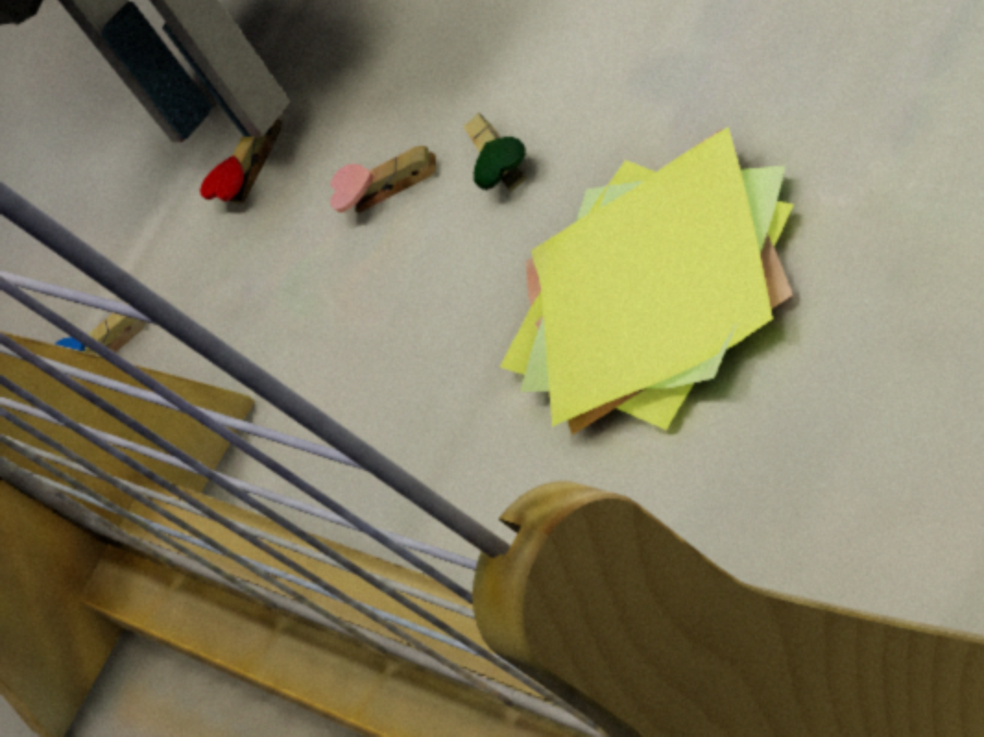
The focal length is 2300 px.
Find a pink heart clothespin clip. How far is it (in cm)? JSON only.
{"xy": [348, 193], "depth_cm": 79.4}
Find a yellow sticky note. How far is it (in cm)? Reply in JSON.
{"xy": [606, 296], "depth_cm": 69.9}
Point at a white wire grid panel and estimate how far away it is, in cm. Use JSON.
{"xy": [423, 495], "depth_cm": 37.8}
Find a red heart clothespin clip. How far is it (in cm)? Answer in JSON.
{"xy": [240, 172], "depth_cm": 83.8}
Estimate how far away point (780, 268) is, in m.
0.672
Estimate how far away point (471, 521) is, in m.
0.387
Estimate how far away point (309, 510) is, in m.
0.464
